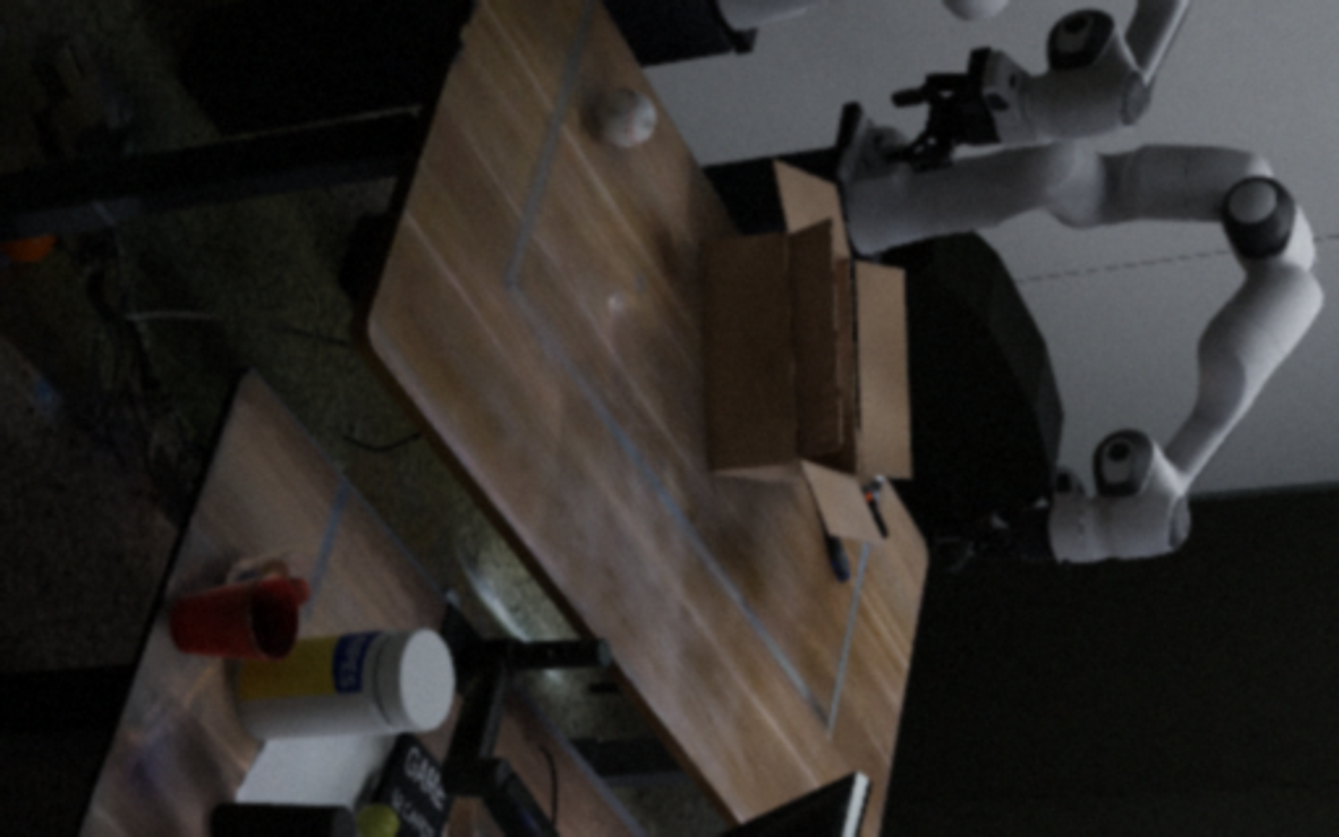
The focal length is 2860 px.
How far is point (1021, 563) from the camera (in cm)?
588.3
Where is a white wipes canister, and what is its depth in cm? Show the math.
Position in the image: (343, 691)
Endpoints: (233, 691), (454, 678)
Size in pixels = √((454 − 233)² + (691 − 678)²) = 221 px
Actual size ≈ 23.4 cm
Distance from the camera = focal length × actual size / size in pixels = 2860 × 23.4 / 221 = 302.8 cm
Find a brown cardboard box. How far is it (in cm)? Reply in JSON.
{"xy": [778, 422], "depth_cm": 377.8}
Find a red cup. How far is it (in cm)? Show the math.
Position in the image: (218, 631)
Endpoints: (170, 617), (297, 617)
Size in pixels = 297 − 170 = 127 px
Actual size ≈ 12.9 cm
Distance from the camera = focal length × actual size / size in pixels = 2860 × 12.9 / 127 = 290.5 cm
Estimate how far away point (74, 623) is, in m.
3.97
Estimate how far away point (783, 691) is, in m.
3.97
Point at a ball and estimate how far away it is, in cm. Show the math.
Position in the image: (631, 124)
Endpoints: (596, 117), (656, 117)
Size in pixels = 656 − 596 = 60 px
Actual size ≈ 7.6 cm
Distance from the camera = focal length × actual size / size in pixels = 2860 × 7.6 / 60 = 362.3 cm
